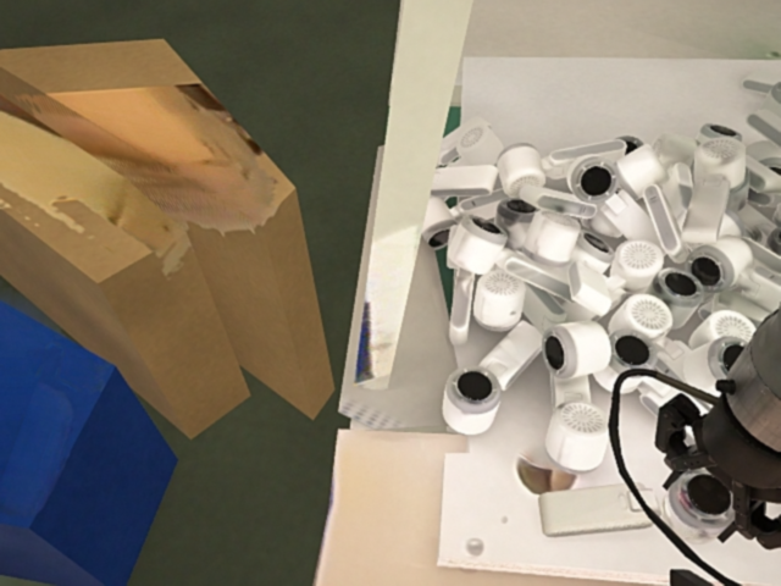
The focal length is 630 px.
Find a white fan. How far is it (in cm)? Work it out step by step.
Position in the image: (590, 517)
Edge pixels: (593, 487), (597, 533)
Span in pixels = √((597 - 593)² + (533 - 487)²) = 46 px
True span ≈ 4.1 cm
Distance = focal length · true span / span in pixels = 630 · 4.1 / 46 = 56.2 cm
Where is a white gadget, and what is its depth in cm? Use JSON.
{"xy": [768, 131], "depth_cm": 89.7}
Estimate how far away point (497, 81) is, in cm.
111.9
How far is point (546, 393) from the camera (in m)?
0.712
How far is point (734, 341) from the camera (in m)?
0.645
